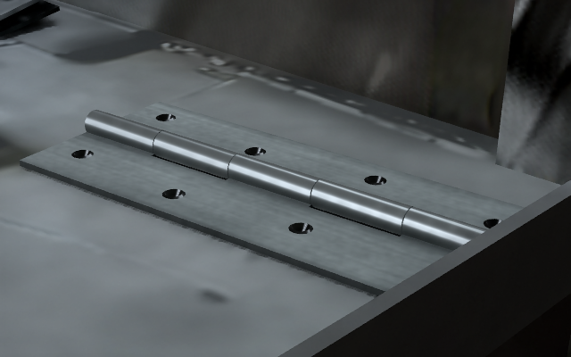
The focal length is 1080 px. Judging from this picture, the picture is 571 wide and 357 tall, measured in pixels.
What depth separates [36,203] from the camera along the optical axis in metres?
0.27

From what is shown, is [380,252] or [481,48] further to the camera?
[481,48]

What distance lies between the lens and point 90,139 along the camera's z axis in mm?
302

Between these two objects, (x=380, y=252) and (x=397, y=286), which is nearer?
(x=397, y=286)

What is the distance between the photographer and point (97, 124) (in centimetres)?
30.3

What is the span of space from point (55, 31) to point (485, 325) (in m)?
0.23

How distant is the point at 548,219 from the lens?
233 millimetres

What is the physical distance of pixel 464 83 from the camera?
317 mm

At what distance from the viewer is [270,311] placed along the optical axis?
0.23 m

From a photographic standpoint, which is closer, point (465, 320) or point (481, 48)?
point (465, 320)

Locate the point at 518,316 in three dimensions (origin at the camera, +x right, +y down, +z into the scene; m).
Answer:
(0.051, 0.030, 0.236)

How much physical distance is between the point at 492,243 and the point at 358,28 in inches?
5.35

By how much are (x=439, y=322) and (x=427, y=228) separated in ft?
0.14

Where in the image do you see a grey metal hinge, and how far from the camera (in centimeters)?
(258, 181), 27.4 centimeters

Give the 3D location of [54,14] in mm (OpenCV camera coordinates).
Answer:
(-90, -64, 421)

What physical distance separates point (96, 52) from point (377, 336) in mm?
217

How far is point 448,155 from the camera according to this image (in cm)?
30.2

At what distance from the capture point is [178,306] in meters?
0.23
